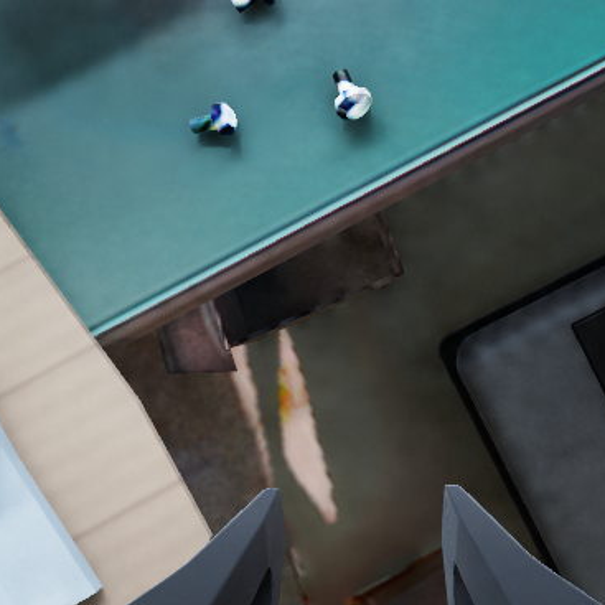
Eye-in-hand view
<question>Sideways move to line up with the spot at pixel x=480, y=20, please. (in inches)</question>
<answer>1.4 inches right</answer>
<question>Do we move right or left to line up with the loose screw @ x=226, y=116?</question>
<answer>Left</answer>
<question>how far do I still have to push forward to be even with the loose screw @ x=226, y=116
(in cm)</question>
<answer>7.5 centimeters</answer>
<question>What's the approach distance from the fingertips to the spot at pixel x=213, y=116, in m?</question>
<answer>0.073 meters</answer>
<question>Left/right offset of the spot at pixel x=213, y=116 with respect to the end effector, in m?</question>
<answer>0.039 meters left</answer>
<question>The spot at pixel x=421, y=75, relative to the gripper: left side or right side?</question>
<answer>Right</answer>
